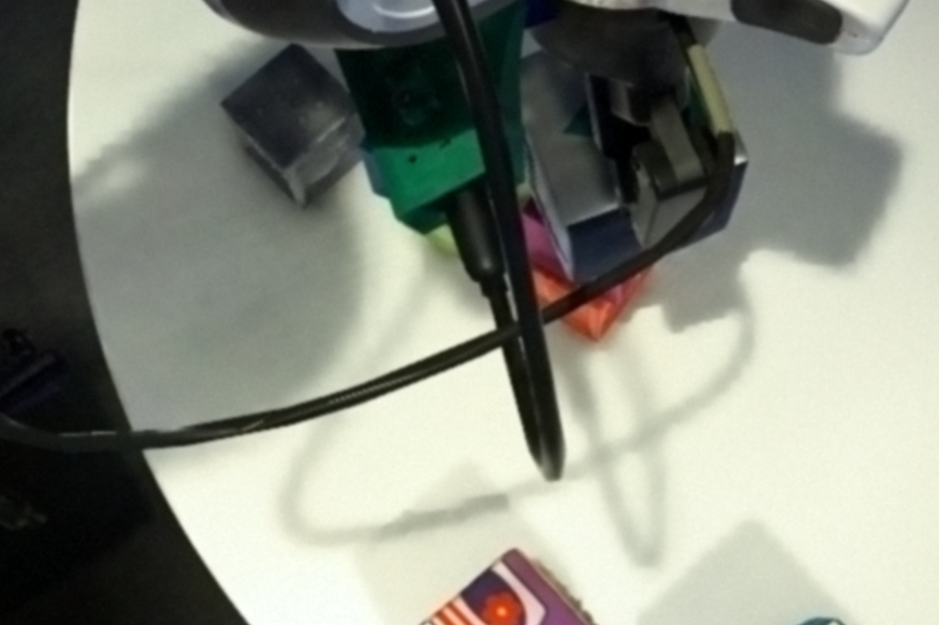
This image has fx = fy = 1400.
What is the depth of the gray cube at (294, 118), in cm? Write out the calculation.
Real span ≈ 7.6 cm
Edges: (255, 73), (344, 176)
Span in pixels = √((344 − 255)² + (176 − 73)²) = 136 px
Distance from the camera = focal length × real span / span in pixels = 1400 × 7.6 / 136 = 78.2 cm
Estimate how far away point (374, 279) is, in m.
0.754
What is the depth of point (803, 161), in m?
0.739
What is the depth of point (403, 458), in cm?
72.3
